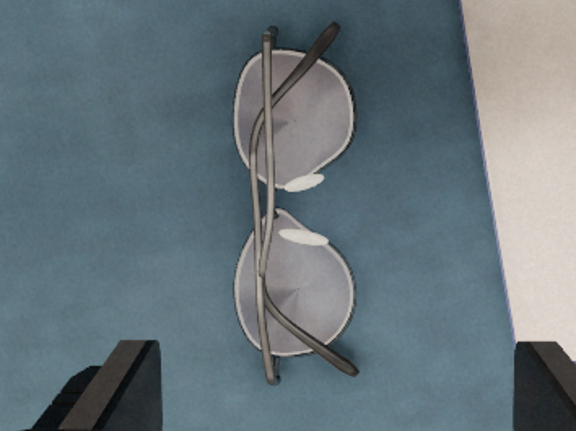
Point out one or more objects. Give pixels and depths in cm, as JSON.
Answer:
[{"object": "glasses", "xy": [318, 106], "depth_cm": 28.5}]

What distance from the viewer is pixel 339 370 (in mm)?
302

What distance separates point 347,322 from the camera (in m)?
0.300

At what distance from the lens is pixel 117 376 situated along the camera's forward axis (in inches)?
5.17

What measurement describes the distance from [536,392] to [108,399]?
0.072m

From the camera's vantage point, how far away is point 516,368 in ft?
0.482

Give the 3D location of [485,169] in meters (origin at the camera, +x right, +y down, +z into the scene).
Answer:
(0.075, -0.018, 0.288)

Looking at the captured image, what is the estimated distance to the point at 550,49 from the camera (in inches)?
10.81

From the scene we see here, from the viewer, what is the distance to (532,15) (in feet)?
0.892

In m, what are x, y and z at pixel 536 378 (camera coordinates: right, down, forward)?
(0.043, 0.028, 0.134)

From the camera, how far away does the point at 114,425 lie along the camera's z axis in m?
0.120

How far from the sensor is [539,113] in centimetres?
28.0
